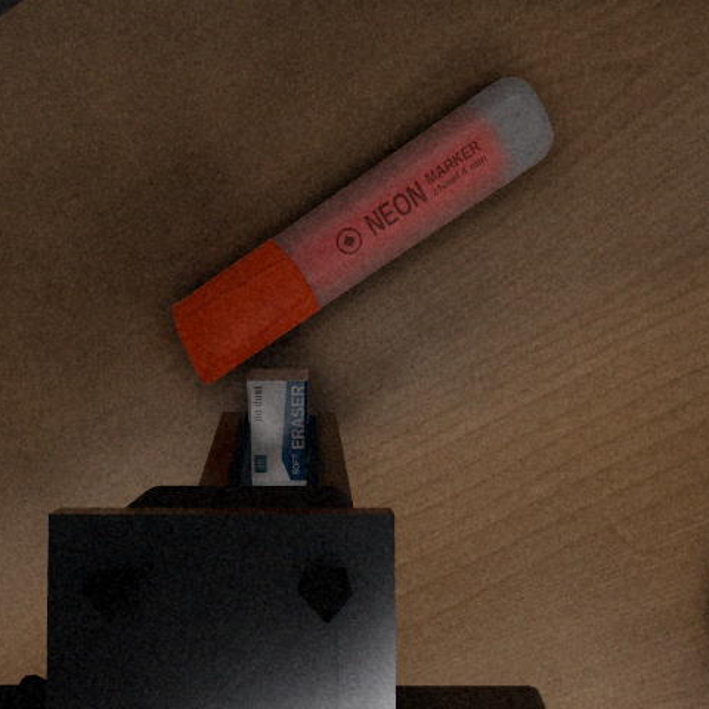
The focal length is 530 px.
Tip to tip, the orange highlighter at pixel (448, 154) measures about 7.4 cm.
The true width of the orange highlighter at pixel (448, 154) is 2.3 cm.
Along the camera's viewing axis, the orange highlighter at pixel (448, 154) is 13.8 cm out.
